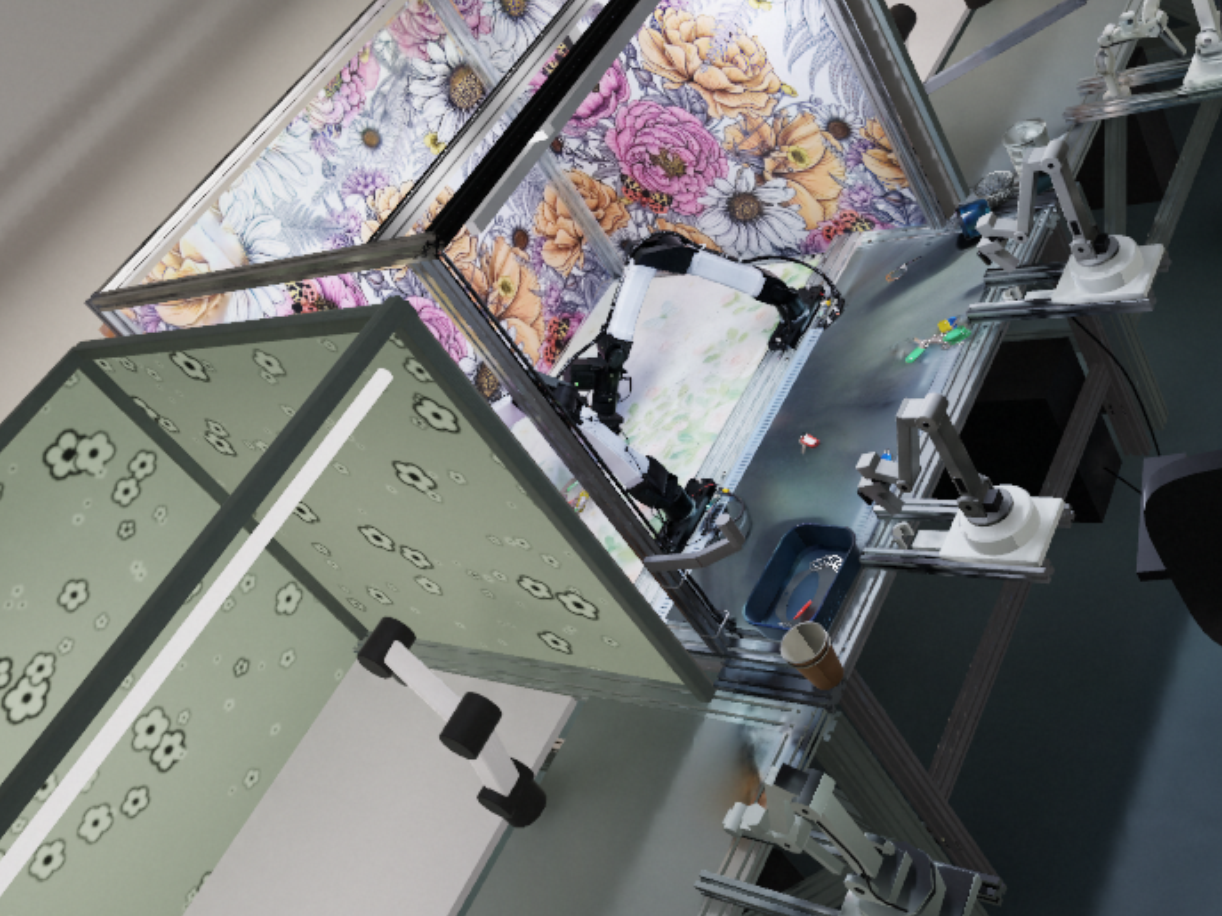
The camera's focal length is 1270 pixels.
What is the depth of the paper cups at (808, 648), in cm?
217.0
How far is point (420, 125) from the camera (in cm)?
318.3
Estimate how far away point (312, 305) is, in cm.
296.6
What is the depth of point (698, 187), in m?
3.274
